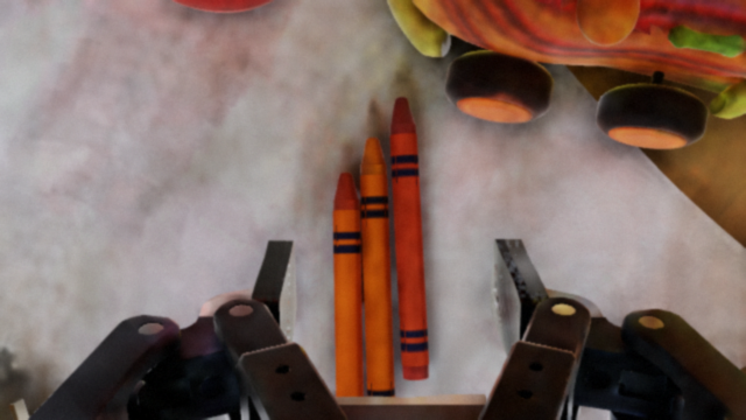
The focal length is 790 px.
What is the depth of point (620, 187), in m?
0.231
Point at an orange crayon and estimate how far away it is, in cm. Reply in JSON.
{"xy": [382, 336], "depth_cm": 22.1}
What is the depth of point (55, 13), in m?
0.216
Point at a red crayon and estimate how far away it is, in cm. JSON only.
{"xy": [410, 296], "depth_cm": 22.1}
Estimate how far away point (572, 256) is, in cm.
23.1
